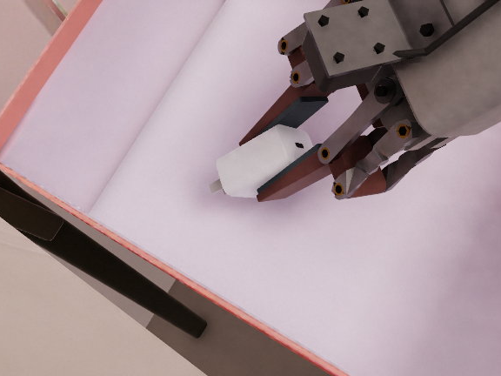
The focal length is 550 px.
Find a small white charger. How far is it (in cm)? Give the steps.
Pixel: (249, 166)
Opposite edges: (211, 193), (308, 136)
Size in the image = √((308 - 211)² + (193 - 136)²) = 113 px
Physical size ≈ 6.7 cm
Depth = focal length × physical size / size in the image = 550 × 6.7 / 113 = 32.6 cm
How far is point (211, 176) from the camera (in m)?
0.387
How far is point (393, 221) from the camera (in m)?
0.334
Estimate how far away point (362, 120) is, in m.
0.238
